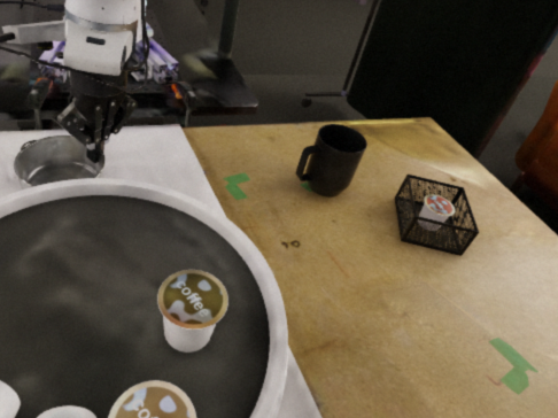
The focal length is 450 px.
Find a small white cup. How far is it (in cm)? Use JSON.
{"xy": [199, 300], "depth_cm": 32.5}
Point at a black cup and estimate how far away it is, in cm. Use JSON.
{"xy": [326, 162], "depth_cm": 73.5}
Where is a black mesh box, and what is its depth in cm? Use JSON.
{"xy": [404, 234], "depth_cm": 72.3}
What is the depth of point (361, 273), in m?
0.67
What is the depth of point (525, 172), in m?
1.98
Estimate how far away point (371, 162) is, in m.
0.89
